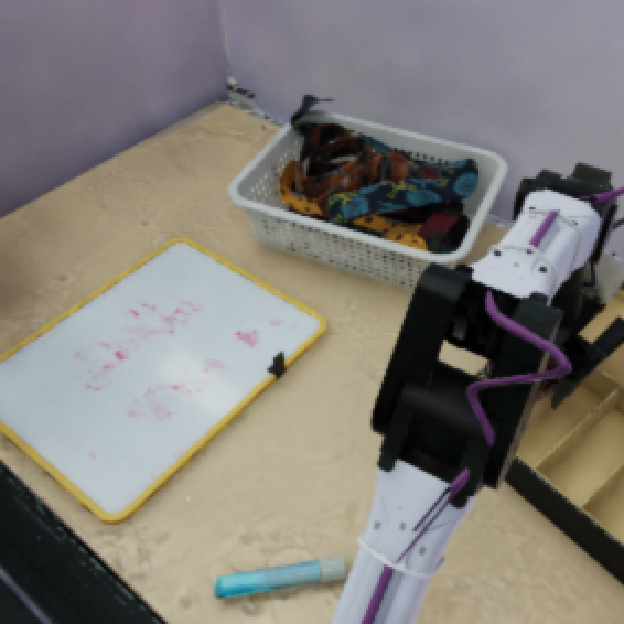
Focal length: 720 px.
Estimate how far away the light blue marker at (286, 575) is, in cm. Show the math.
True size ~ 12.5 cm
Endpoints: (214, 588), (345, 566)
Apparent size = sqrt((345 - 214)**2 + (588 - 566)**2) = 133 px
Depth = focal length * true size / apparent size = 720 * 12.5 / 133 = 67.7 cm
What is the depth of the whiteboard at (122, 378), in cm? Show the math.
True size ~ 35.8 cm
Endpoints: (33, 463), (240, 268)
Apparent size = sqrt((240 - 33)**2 + (463 - 268)**2) = 284 px
Depth = focal length * true size / apparent size = 720 * 35.8 / 284 = 90.8 cm
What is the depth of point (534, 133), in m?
1.039
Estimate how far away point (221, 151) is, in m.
1.252
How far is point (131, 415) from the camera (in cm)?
83.7
